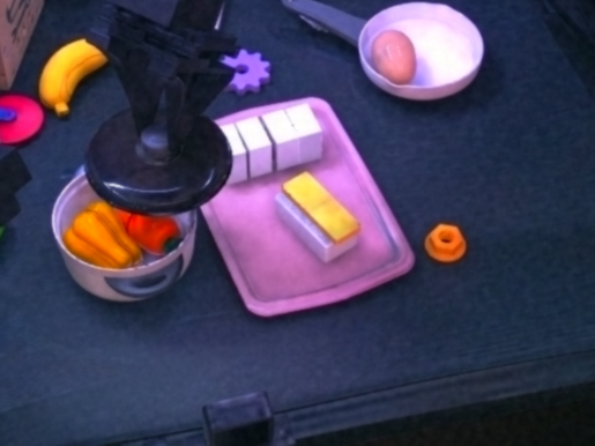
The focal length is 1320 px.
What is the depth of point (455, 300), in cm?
108.1
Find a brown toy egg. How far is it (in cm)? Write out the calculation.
Location: (396, 69)
Edges: (371, 57), (415, 57)
Span in pixels = 415 - 371 = 44 px
True span: about 4.2 cm
Depth = focal length * true span / span in pixels = 1320 * 4.2 / 44 = 126.0 cm
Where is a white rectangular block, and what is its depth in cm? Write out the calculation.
Location: (311, 136)
Edges: (298, 105), (314, 160)
Span in pixels = sqrt((314 - 298)^2 + (160 - 105)^2) = 57 px
True span: about 5.1 cm
Depth = focal length * true span / span in pixels = 1320 * 5.1 / 57 = 118.1 cm
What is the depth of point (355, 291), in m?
1.074
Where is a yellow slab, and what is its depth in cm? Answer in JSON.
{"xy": [319, 212], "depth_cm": 109.9}
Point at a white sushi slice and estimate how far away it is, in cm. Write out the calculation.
Location: (255, 131)
Edges: (249, 119), (263, 174)
Span in pixels = sqrt((263 - 249)^2 + (174 - 119)^2) = 57 px
True span: about 5.0 cm
Depth = focal length * true span / span in pixels = 1320 * 5.0 / 57 = 115.8 cm
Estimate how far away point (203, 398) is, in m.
1.019
